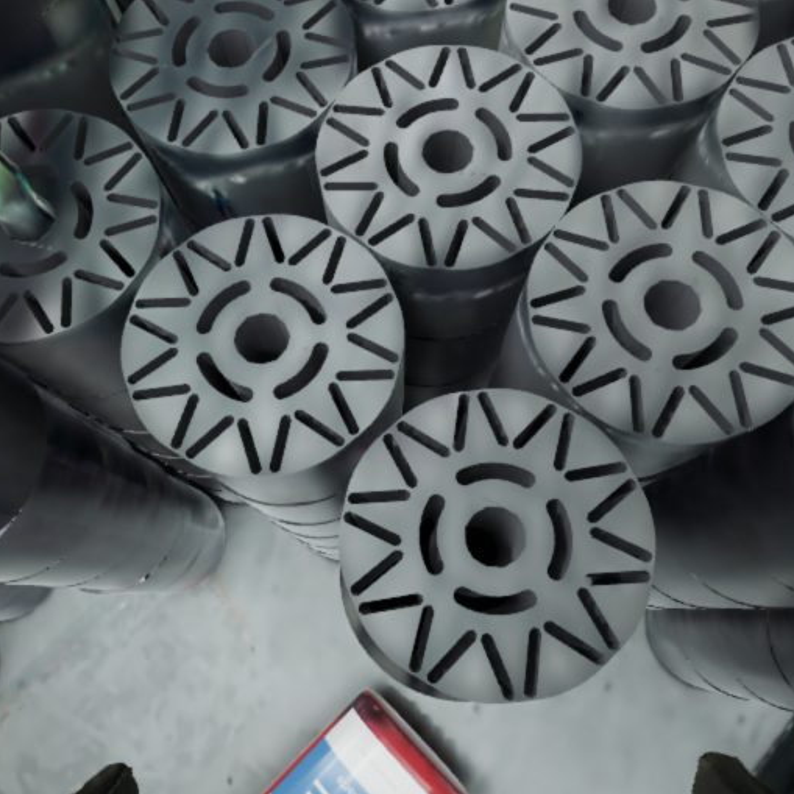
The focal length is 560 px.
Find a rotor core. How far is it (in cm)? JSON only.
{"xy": [577, 513], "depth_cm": 13.2}
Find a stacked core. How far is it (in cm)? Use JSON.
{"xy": [69, 482], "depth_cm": 19.8}
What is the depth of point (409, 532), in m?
0.13
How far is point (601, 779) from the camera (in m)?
0.34
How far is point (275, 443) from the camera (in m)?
0.14
